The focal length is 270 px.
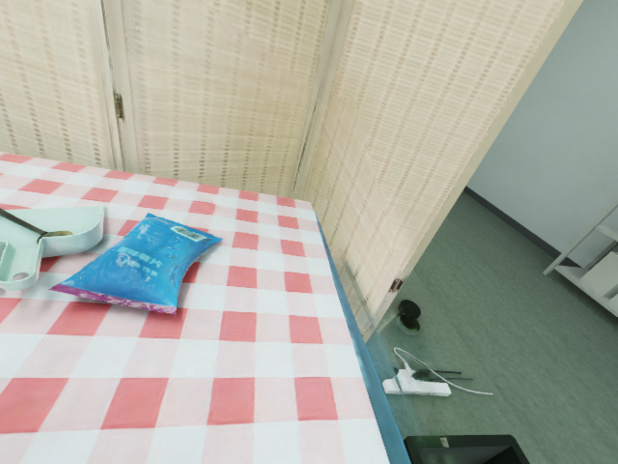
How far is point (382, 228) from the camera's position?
37.45 inches

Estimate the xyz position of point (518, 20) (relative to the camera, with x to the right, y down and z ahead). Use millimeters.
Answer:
(481, -485, 621)

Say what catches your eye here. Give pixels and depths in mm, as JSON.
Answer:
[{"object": "blue snack bag", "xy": [154, 243], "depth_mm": 339}, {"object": "green dustpan", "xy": [24, 252], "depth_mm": 296}, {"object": "power strip", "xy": [401, 381], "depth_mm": 1094}]

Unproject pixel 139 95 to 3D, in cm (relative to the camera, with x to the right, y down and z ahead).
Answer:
(-32.0, -25.8, 50.9)

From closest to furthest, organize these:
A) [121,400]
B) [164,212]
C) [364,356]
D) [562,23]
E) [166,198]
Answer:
[121,400]
[364,356]
[164,212]
[166,198]
[562,23]

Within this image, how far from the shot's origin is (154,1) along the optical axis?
1.485 feet

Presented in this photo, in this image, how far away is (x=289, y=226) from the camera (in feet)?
1.689

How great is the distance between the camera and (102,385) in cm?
23.7

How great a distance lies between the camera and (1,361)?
23.2 centimetres

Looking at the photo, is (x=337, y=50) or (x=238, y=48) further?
(x=337, y=50)

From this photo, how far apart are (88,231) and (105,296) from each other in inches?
4.02

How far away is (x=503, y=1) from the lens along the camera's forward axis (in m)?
0.610

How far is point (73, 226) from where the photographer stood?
37.4 centimetres

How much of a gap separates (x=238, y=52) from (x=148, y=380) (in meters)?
0.617

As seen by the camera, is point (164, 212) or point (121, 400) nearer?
point (121, 400)

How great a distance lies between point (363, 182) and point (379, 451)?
28.98 inches

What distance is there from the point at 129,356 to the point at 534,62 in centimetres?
96.8

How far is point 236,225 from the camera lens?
470 mm
